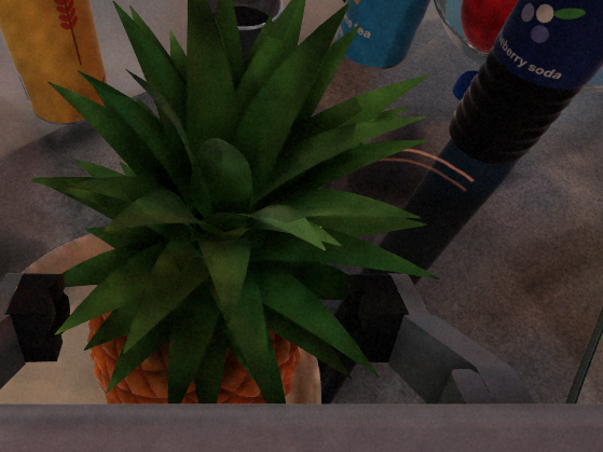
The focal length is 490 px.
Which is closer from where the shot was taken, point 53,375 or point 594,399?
point 53,375

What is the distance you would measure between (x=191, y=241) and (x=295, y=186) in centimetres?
5.6

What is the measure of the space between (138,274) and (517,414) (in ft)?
0.300

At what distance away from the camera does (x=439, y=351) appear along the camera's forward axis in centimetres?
12.0

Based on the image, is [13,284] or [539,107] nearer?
[13,284]

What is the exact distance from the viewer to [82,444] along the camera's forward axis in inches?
2.98

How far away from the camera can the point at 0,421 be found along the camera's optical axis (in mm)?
77

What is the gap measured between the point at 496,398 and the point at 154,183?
0.089 meters

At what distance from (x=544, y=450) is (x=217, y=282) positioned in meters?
0.061

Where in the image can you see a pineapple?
(238, 167)

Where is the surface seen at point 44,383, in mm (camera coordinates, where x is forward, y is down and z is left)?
(258, 90, 146)

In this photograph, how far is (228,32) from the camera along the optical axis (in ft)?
0.420

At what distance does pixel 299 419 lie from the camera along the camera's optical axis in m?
0.087

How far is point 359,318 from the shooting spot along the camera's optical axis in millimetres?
132

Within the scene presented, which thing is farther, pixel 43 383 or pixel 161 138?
pixel 43 383

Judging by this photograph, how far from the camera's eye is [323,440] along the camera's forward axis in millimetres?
84

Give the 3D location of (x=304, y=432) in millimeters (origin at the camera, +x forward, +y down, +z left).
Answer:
(85, 35, 0)

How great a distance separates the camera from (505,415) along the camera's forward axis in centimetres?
9.5
